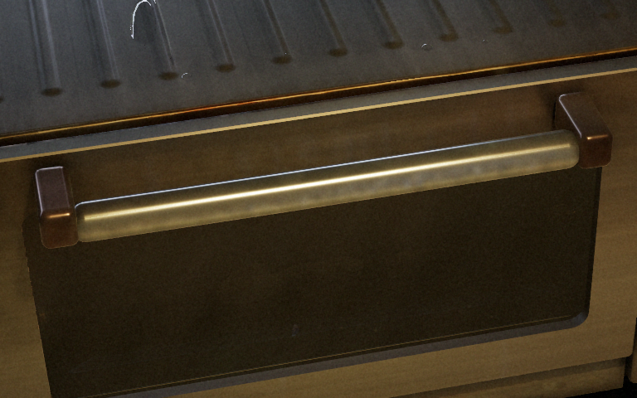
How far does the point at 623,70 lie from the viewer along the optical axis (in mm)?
812

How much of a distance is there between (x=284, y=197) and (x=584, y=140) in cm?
14.5

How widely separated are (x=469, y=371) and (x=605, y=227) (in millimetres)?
112

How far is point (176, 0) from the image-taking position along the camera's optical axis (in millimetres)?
874

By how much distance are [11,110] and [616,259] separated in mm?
329

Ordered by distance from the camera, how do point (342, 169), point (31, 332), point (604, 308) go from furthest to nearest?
point (604, 308) > point (31, 332) > point (342, 169)

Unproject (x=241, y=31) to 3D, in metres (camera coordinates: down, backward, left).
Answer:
(-0.085, -0.846, 0.039)

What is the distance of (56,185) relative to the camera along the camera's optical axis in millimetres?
758

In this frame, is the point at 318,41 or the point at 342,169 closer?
the point at 342,169

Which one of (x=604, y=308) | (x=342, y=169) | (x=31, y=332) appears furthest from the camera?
(x=604, y=308)

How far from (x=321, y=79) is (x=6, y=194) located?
0.161 m

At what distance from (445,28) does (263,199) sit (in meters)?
0.148

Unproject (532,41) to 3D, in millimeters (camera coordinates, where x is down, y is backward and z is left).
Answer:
(-79, -830, -107)

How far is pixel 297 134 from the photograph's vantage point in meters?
0.792

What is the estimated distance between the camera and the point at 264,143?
0.791m

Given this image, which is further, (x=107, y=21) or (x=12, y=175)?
(x=107, y=21)

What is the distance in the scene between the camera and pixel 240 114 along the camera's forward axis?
2.594 feet

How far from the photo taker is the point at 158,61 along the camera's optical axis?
824 mm

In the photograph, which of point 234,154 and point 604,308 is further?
point 604,308

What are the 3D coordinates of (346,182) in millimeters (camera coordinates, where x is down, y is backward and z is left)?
(-7, -766, -13)

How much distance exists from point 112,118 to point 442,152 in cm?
15.7

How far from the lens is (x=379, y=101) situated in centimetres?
79.5

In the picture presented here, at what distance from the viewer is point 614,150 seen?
0.840m
